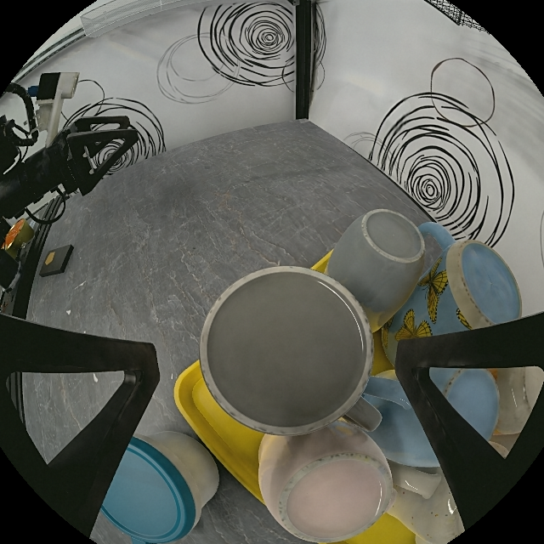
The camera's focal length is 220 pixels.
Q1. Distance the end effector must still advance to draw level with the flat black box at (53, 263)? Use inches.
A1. That'd be 7.2 inches.

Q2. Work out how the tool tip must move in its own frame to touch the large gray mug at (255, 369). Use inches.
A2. I'd say 0.3 inches left, 0.2 inches down and 0.4 inches forward.

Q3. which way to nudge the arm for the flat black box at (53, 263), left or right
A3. Left, judging by the image.

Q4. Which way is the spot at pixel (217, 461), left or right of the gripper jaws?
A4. That's left.

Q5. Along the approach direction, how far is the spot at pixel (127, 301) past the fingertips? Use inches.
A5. Looks like 6.2 inches.

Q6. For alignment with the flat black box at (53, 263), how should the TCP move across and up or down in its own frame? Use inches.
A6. The alignment correction needed for the flat black box at (53, 263) in the end effector's frame is 15.0 inches left and 1.5 inches up.

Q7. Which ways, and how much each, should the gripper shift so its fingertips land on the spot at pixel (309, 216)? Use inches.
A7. 2.0 inches right, 3.9 inches up and 8.8 inches forward in the gripper frame.

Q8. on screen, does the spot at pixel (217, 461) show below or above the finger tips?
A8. In the frame, the spot at pixel (217, 461) is below the finger tips.

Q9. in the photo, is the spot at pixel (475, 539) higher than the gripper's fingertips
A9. No.

